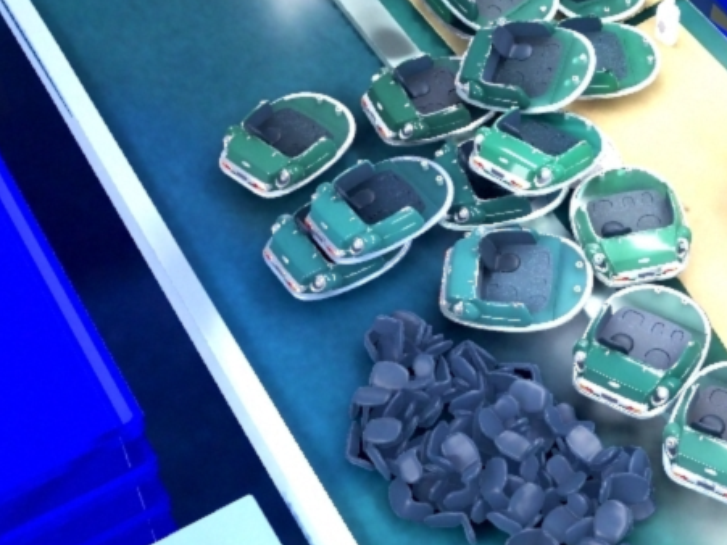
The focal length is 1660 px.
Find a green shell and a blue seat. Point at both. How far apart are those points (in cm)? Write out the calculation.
Green shell: pixel (552, 273), depth ≈ 211.6 cm
Blue seat: pixel (374, 432), depth ≈ 197.5 cm
Difference in the image plane ≈ 28.5 cm
Depth difference = 211.6 − 197.5 = 14.1 cm
Distance = √(difference in the image plane² + depth difference²) = √(28.5² + 14.1²) = 31.8 cm
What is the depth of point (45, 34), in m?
2.501
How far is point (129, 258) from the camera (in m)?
3.131
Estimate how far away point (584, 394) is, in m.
1.998
